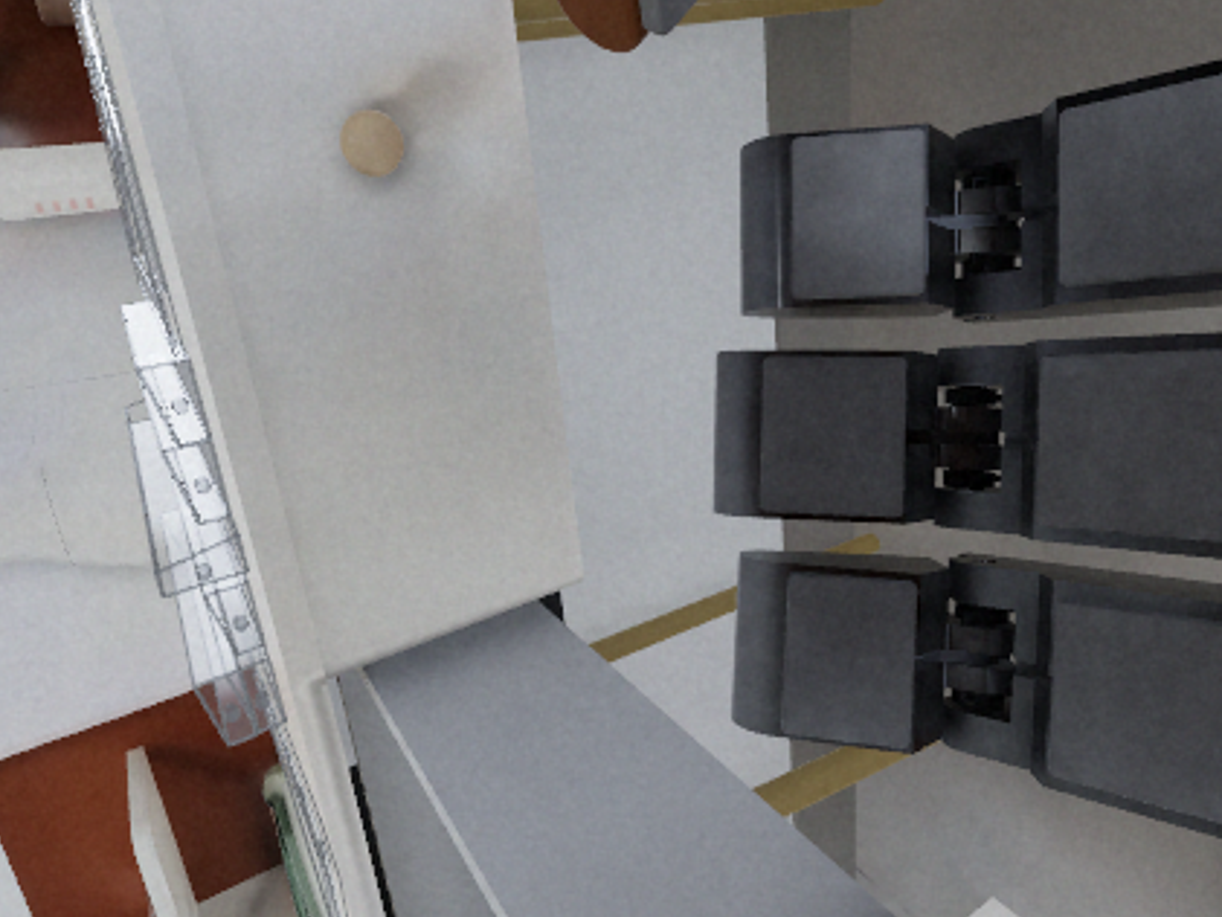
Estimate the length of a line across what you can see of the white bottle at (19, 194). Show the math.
Actual span ≈ 4.2 cm
Edge pixels: (17, 148), (21, 220)
Apparent span = sqrt((21 - 17)^2 + (220 - 148)^2) = 72 px
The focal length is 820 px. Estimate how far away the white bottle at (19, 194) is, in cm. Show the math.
Distance = focal length * actual span / apparent span = 820 * 4.2 / 72 = 47.8 cm
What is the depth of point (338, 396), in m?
0.295
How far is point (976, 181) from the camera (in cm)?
13.7
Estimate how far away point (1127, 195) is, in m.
0.116
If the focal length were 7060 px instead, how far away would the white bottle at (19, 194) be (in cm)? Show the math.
Distance = focal length * actual span / apparent span = 7060 * 4.2 / 72 = 411.8 cm
